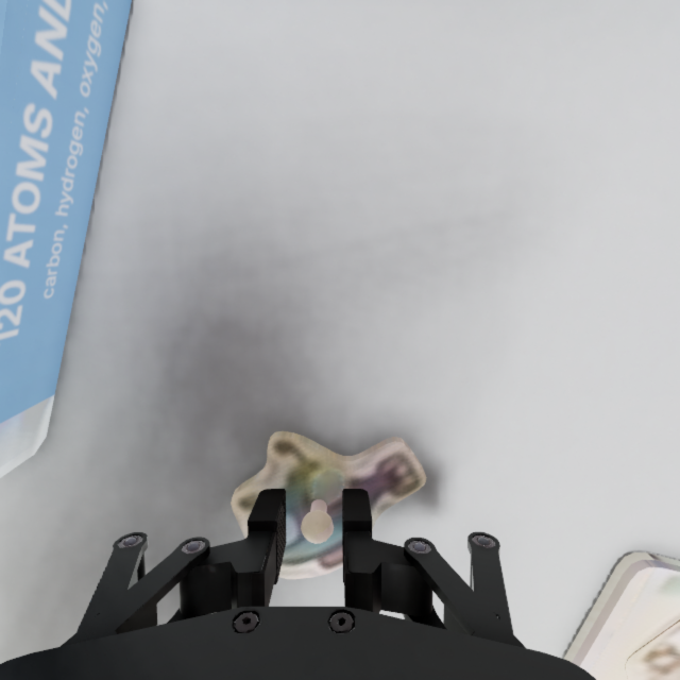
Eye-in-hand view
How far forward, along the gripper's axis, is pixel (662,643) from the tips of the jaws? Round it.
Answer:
1cm
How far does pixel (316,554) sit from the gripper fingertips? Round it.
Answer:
2cm
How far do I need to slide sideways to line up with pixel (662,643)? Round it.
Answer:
right: 12cm
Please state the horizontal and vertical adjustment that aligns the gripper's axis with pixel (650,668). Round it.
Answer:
right: 12cm / down: 6cm
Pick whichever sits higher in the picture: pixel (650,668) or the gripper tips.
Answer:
the gripper tips
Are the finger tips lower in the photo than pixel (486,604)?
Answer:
no
